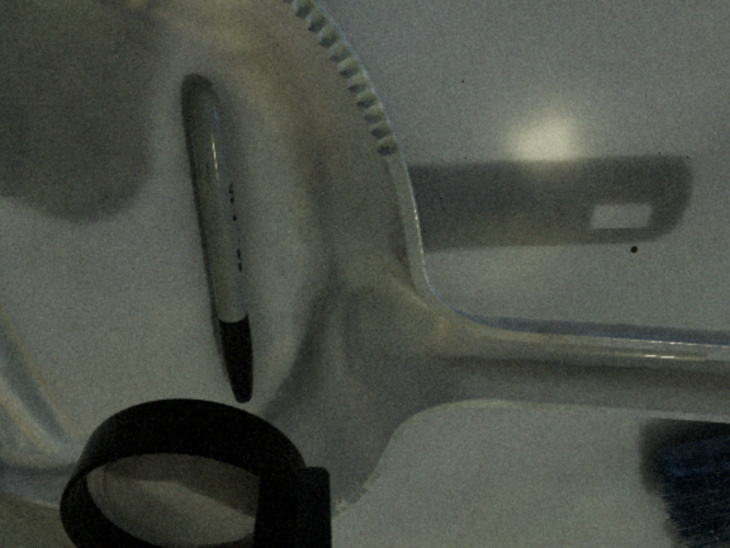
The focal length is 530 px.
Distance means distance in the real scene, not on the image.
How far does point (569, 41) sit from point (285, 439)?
0.142m

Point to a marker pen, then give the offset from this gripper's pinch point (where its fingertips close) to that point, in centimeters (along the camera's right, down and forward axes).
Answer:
[212,142], offset (-3.2, -8.8, 4.5)

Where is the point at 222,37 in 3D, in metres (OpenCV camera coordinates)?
(-0.041, -0.069, 0.151)

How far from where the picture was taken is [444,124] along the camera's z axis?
0.177 metres

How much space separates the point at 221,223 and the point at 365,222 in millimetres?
53

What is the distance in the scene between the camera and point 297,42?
0.124 metres

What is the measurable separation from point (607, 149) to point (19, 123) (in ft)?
0.636

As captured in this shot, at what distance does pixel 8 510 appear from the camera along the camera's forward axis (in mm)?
281

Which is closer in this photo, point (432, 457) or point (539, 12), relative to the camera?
point (539, 12)

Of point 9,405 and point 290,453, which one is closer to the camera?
point 290,453

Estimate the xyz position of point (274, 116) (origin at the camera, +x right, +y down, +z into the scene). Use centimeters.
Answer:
(-2.9, -5.0, 16.7)

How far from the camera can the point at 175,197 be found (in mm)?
181

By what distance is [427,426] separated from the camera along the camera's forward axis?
0.264 metres

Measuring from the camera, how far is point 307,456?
228 mm

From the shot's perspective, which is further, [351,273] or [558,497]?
[558,497]

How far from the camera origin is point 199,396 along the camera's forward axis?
23.8cm

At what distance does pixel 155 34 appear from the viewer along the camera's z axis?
0.151m

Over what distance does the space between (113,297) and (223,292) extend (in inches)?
1.94
